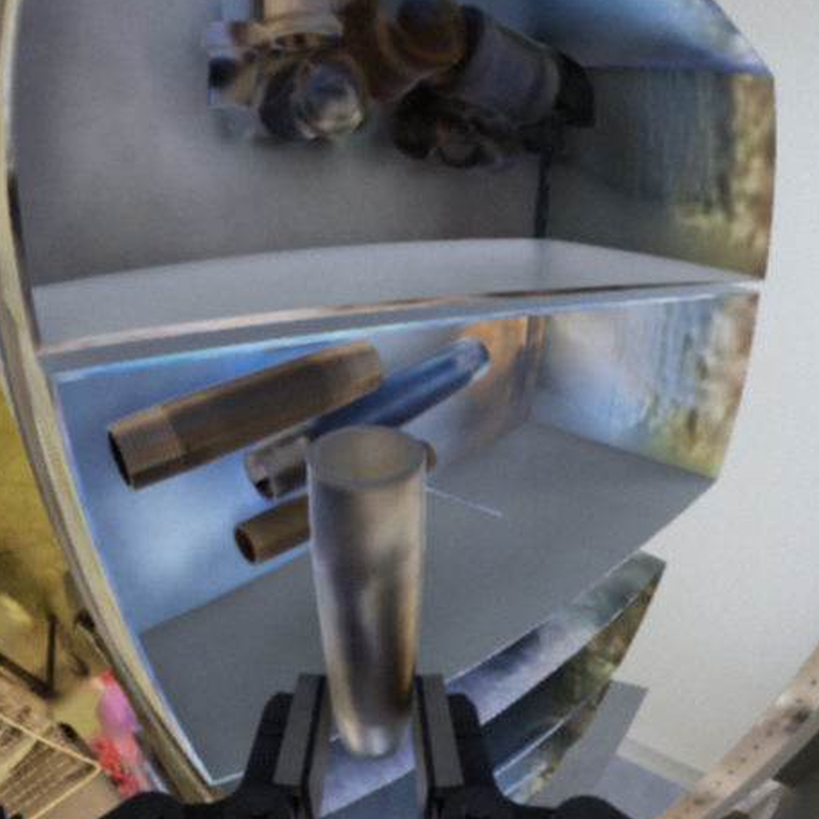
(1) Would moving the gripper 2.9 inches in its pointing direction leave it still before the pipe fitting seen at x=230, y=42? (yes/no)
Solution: No.
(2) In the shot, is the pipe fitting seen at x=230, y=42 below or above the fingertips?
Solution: Above.
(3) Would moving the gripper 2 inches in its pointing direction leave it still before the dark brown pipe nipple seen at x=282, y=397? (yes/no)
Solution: Yes.
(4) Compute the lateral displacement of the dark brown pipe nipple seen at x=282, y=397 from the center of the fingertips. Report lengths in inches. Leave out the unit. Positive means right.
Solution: -1
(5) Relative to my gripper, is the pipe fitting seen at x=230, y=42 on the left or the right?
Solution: left
